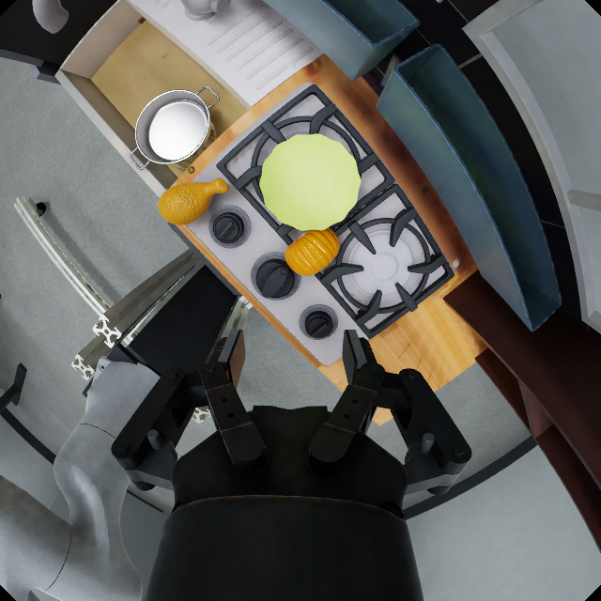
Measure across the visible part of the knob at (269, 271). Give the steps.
Physical size ≈ 6.2 cm
Endpoints: (259, 258), (289, 296)
Size in the image = √((289 - 259)² + (296 - 258)²) = 48 px
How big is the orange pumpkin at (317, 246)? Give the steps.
Physical size ≈ 6.3 cm
Endpoints: (292, 269), (334, 232)
Size in the image = √((334 - 292)² + (269 - 232)²) = 56 px
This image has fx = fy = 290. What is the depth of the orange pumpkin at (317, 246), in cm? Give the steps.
Depth = focal length × physical size / size in the image = 290 × 6.3 / 56 = 32.6 cm
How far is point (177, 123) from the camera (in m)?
0.321
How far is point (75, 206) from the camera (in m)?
0.840
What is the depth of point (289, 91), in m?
0.273
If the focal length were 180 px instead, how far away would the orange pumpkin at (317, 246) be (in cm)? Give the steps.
Depth = focal length × physical size / size in the image = 180 × 6.3 / 56 = 20.2 cm
